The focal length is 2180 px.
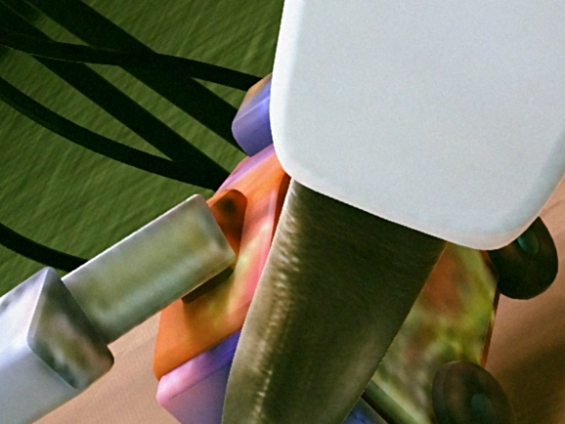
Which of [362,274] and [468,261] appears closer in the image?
[362,274]

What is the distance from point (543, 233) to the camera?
44.9 cm

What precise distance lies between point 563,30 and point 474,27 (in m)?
0.011

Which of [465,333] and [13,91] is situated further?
[13,91]

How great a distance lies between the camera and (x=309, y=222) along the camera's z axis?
348mm

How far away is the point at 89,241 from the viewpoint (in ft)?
7.799

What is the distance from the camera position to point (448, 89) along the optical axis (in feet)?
0.886

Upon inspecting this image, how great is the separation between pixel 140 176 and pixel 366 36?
2149 mm

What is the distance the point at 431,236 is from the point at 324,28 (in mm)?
74

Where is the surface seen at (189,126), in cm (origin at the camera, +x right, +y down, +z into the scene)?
(-10.3, -9.5, 241.1)

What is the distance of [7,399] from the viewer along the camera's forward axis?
1.187ft

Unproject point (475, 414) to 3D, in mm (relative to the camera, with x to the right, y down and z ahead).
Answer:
(36, 38, 406)

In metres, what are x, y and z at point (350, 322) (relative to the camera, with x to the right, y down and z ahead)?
(0.012, 0.019, 0.371)

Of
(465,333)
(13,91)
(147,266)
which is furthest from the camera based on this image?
(13,91)

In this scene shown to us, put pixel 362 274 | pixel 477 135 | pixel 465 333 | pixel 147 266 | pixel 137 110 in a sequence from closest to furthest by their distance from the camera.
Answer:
pixel 477 135, pixel 362 274, pixel 147 266, pixel 465 333, pixel 137 110

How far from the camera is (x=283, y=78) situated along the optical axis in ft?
0.908

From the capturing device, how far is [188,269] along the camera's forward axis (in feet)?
1.286

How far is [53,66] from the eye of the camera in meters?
1.769

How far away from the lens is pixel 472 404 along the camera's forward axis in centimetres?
40.7

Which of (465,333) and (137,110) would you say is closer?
(465,333)

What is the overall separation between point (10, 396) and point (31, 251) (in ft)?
1.868

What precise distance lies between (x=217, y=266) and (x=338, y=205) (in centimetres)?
6.3
